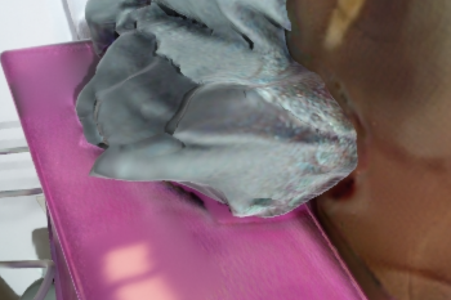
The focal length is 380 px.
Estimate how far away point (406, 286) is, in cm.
18.2
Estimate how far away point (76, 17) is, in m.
0.31
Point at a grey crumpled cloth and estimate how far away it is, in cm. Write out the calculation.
Position in the image: (211, 61)
Edges: (80, 92), (332, 96)
Size in pixels = √((332 - 80)² + (96 - 92)²) = 252 px
Actual size ≈ 11.5 cm
Depth = focal length × actual size / size in pixels = 380 × 11.5 / 252 = 17.3 cm
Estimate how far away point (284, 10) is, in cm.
17.8
